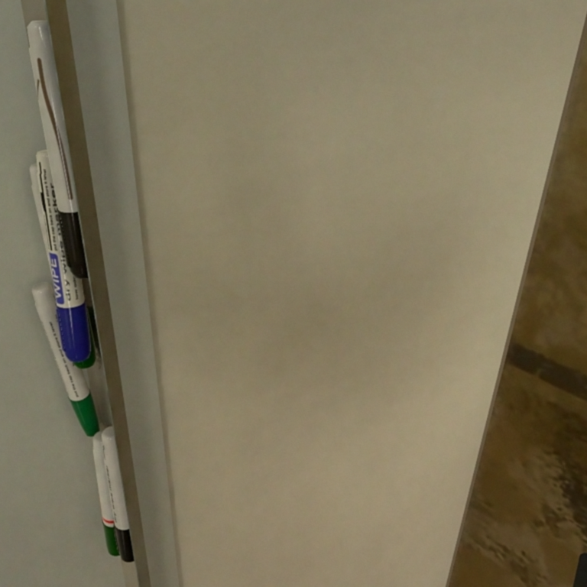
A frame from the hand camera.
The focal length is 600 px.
<question>fingertips to the surface at (52, 215) under 54 cm?</question>
<answer>Yes</answer>
<question>Looking at the image, how far left or right of the fingertips is the surface at (85, 169) (cm)? Roughly is fine.</question>
<answer>11 cm to the left</answer>
<question>Identify whether the surface at (79, 265) is left or right of the gripper in the image.</question>
<answer>Left</answer>
